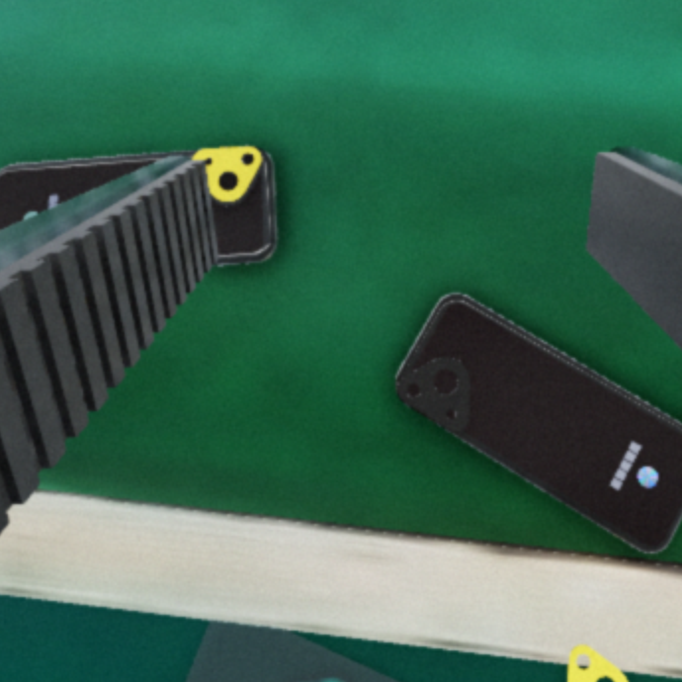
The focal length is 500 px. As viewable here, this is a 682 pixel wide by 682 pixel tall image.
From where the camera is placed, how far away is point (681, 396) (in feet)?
0.63

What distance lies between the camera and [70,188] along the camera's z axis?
0.20 m

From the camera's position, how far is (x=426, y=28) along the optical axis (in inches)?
7.12

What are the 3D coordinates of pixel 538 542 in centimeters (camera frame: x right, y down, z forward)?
(7.9, 6.7, 21.0)

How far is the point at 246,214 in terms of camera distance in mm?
196

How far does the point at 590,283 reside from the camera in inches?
7.48

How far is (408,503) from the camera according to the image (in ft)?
0.70

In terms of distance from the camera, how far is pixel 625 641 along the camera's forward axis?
8.18 inches

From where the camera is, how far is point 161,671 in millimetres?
235

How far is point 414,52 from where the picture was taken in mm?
183
